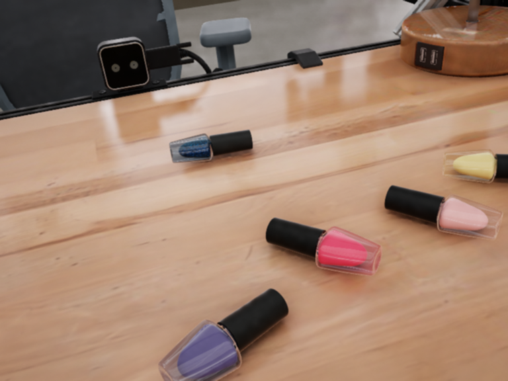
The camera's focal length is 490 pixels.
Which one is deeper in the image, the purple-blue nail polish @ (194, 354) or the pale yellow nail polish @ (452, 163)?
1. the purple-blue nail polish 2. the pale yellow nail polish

2

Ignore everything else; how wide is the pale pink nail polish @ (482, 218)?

20 millimeters

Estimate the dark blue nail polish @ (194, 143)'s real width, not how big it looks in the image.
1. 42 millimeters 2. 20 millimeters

2

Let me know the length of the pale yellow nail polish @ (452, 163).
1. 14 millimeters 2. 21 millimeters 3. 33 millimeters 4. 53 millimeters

3

